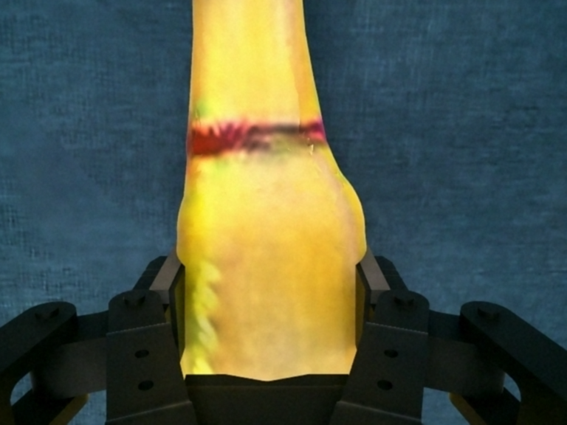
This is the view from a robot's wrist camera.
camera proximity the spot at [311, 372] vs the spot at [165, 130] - The spot at [311, 372].
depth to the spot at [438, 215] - 7.6 in.
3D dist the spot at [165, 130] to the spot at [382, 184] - 3.6 in.
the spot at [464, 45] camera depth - 6.8 in.
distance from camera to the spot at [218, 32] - 4.9 in.
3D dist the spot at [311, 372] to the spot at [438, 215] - 3.9 in.
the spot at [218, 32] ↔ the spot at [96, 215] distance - 4.2 in.
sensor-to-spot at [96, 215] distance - 7.6 in.
